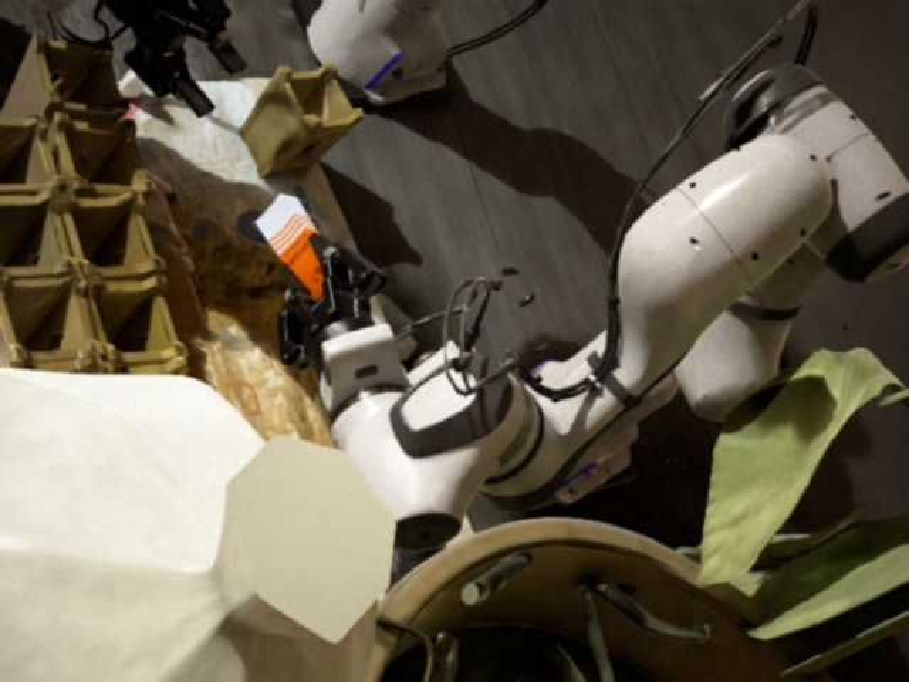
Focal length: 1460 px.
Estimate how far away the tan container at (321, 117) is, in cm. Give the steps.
Real span ≈ 14.0 cm
Edges: (252, 156), (334, 79)
Apparent span = √((334 − 252)² + (156 − 79)²) = 112 px
Depth = focal length × real span ÷ apparent span = 1460 × 14.0 ÷ 112 = 182.5 cm
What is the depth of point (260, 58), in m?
1.945
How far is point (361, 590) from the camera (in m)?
0.595
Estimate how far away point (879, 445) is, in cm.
233.3
